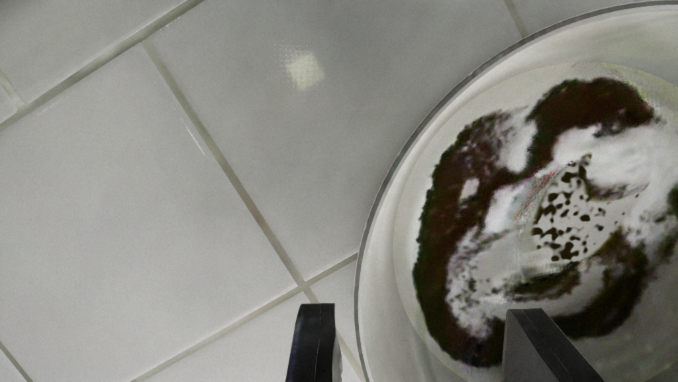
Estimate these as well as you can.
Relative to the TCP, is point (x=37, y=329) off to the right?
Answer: no
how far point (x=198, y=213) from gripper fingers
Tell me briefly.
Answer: 11.7 centimeters from the fingertips.
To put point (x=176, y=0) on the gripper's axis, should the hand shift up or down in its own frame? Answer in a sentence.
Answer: In the gripper's frame, pointing straight at point (x=176, y=0) requires the gripper to move up.
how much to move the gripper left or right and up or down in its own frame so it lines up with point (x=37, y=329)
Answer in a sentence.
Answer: The gripper should go 13.0 centimeters left and 4.2 centimeters down.
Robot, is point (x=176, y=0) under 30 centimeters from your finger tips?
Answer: yes
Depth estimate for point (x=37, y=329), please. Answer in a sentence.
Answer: It's 21.7 centimeters away.
